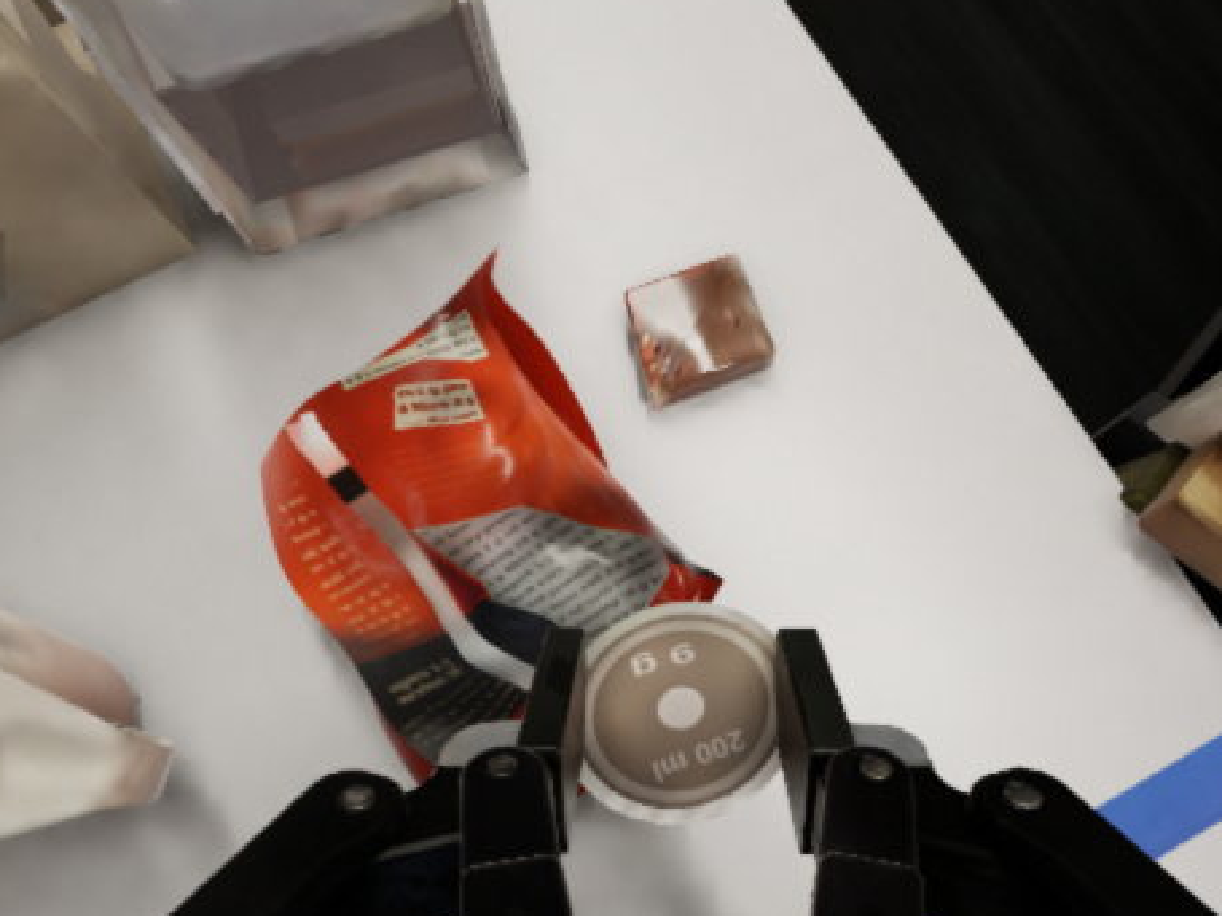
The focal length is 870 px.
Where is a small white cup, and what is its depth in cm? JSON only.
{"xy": [694, 680], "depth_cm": 16.6}
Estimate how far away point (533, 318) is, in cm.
34.2
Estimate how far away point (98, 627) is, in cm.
31.9
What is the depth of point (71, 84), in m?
0.293
